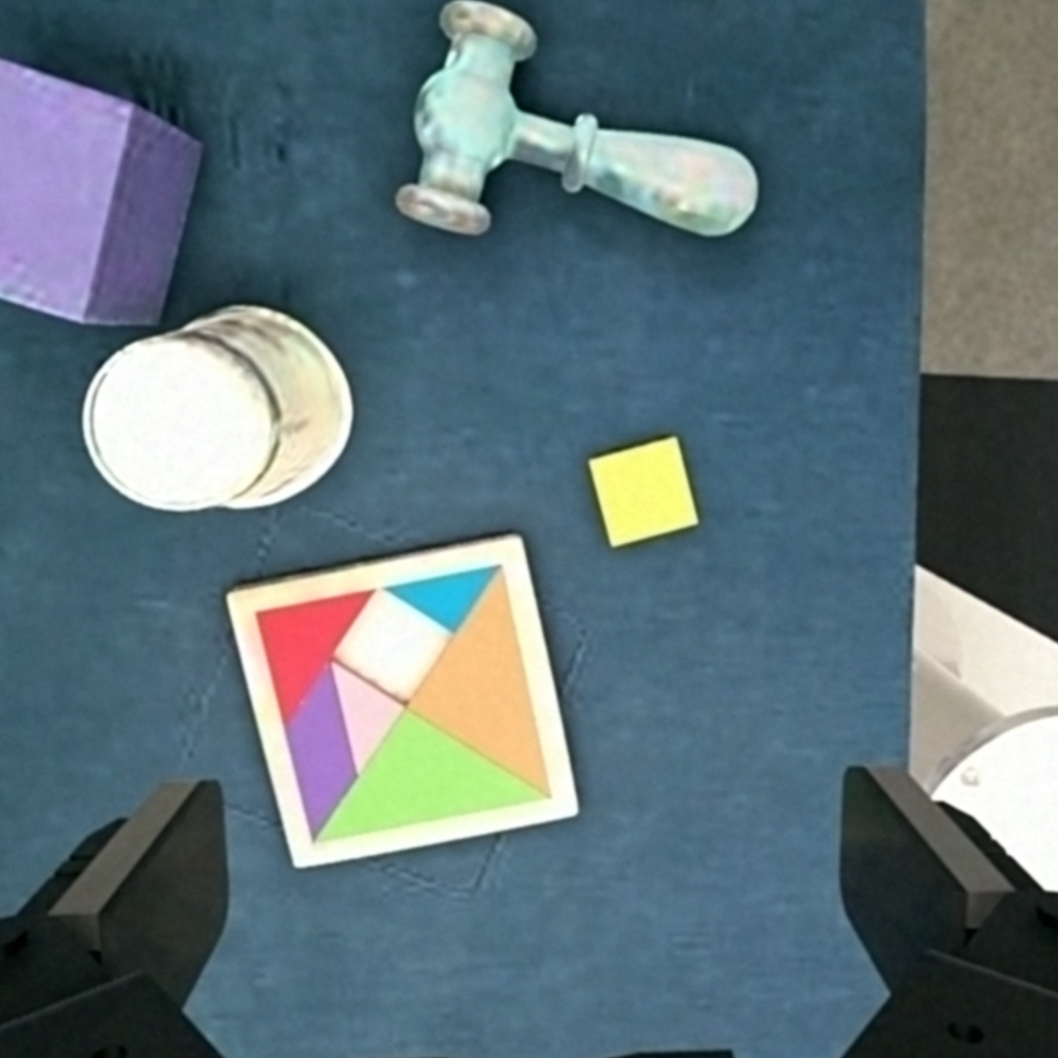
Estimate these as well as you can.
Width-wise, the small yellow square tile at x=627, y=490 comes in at 35 millimeters.
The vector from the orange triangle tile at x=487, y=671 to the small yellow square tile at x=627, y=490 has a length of 93 millimeters.
